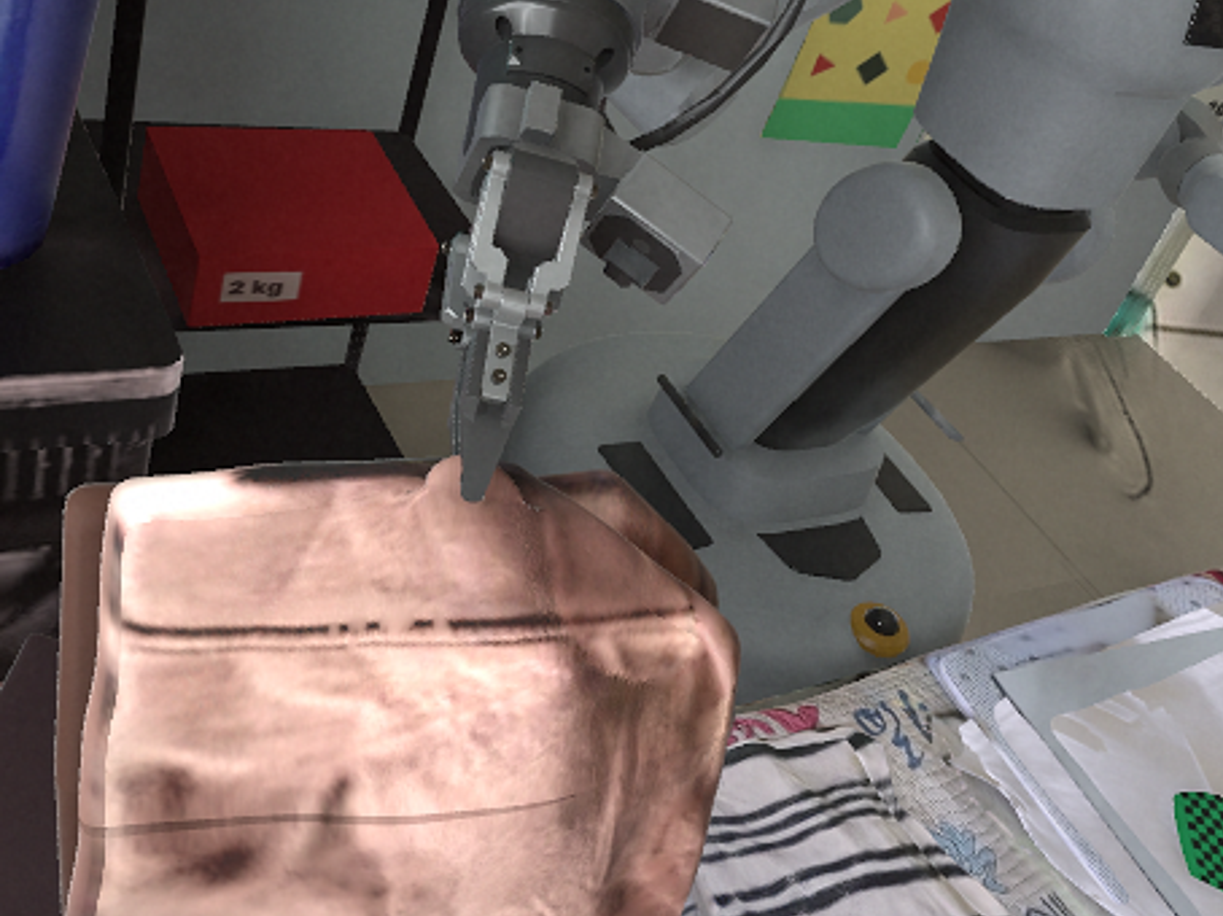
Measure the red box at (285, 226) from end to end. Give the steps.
True size ≈ 25.8 cm
Edge pixels: (148, 226), (428, 226)
Size in pixels = 428 - 148 = 280 px
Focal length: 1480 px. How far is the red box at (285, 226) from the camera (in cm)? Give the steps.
Distance from the camera = focal length * true size / size in pixels = 1480 * 25.8 / 280 = 136.4 cm
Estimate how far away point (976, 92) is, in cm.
131.4
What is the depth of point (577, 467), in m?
1.663
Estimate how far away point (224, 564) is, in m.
0.501
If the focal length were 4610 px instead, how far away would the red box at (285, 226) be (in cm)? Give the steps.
Distance from the camera = focal length * true size / size in pixels = 4610 * 25.8 / 280 = 424.8 cm
